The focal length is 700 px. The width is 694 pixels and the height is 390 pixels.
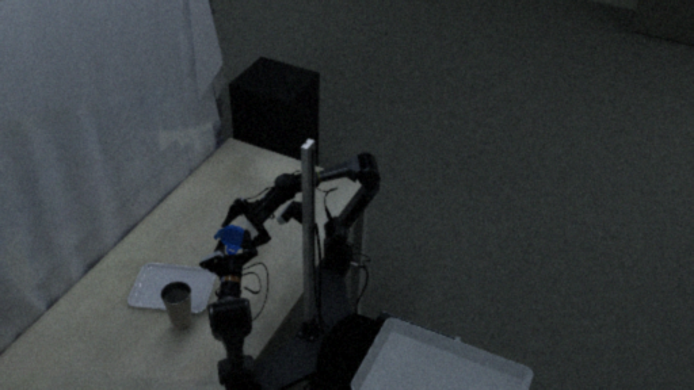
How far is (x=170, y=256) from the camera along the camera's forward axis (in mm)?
2411

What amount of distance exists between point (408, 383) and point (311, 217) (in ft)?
1.94

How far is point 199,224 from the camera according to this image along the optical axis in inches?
99.95

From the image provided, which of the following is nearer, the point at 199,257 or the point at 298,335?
the point at 298,335

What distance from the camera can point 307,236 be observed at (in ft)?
6.11

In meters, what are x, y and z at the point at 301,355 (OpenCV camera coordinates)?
(-0.134, 0.475, 2.066)

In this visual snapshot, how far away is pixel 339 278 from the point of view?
91.16 inches

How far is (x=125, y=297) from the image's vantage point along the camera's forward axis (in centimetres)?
226.8

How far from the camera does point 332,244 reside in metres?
2.25

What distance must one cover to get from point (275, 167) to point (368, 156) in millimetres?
761

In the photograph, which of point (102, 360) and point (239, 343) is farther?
point (102, 360)

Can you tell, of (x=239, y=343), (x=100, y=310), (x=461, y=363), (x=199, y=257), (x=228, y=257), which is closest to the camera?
(x=239, y=343)

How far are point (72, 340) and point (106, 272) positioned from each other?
0.926ft

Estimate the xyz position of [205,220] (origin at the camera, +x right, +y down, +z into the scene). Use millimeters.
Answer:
(-518, 92, 2556)

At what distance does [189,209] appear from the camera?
2.60 meters

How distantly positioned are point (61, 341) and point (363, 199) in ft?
3.34

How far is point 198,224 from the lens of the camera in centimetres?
253.8

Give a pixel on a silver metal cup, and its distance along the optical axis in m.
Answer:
(178, 295), 2.129 m
